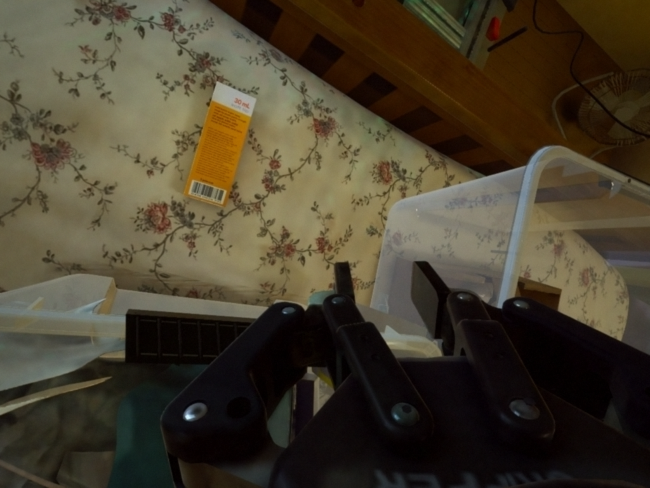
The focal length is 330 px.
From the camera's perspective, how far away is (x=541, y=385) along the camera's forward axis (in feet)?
0.374

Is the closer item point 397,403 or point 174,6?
point 397,403

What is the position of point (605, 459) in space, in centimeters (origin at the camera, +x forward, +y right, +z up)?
(6.8, 5.7, -4.4)

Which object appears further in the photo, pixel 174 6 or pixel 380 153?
pixel 380 153

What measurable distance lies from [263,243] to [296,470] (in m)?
0.417

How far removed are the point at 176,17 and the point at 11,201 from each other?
28.5 cm

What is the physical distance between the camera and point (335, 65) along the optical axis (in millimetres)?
495

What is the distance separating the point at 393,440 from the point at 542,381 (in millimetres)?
78

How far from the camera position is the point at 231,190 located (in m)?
0.446

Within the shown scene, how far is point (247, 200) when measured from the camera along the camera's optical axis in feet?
1.496

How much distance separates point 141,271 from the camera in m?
0.417

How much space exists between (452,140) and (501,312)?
20.70 inches

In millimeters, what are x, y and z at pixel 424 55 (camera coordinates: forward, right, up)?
(418, 125, 236)

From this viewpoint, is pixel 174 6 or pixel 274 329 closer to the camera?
pixel 274 329

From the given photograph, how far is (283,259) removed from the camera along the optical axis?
0.487m

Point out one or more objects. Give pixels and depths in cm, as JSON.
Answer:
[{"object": "orange small box", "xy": [228, 105], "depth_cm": 39.5}]

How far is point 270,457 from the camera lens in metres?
0.076

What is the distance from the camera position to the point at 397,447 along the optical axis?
0.222ft
